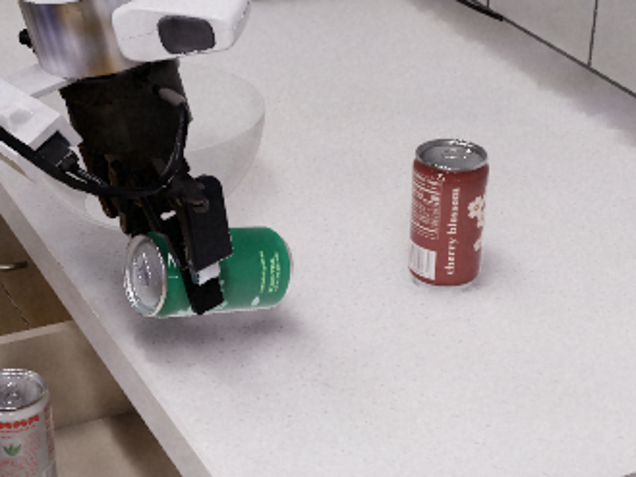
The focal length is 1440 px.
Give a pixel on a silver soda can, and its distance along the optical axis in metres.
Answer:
(8, 396), 1.070 metres

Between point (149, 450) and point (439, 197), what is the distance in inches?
13.09

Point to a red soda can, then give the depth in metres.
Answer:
[462,168], 1.044 metres

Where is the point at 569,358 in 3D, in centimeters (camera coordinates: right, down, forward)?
(17.9, 8.5, 101.2)

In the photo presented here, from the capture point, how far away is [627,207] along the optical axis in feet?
4.033

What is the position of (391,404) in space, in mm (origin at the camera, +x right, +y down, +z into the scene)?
(49, 111, 958)

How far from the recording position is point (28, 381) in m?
1.090

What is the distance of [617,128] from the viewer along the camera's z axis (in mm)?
1382

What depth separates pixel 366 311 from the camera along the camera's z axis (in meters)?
1.066

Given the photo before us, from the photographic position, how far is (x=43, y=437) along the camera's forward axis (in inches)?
42.49

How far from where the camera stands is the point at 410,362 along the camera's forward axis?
3.297 ft

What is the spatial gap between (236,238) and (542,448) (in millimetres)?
248

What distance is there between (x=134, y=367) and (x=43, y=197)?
0.278 m

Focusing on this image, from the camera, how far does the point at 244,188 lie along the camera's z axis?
1248 millimetres

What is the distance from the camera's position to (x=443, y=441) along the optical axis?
0.921m
